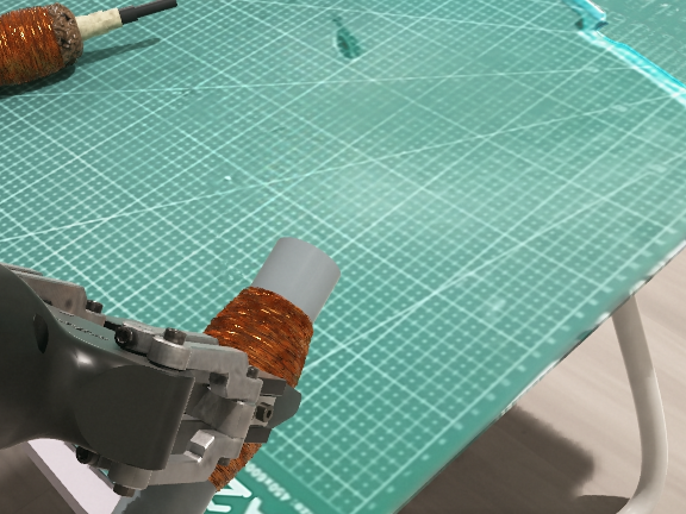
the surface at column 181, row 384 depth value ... 32 cm
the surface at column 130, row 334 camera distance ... 32 cm
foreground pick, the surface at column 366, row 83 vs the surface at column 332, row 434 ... the surface at column 332, row 434
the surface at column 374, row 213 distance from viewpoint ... 61 cm
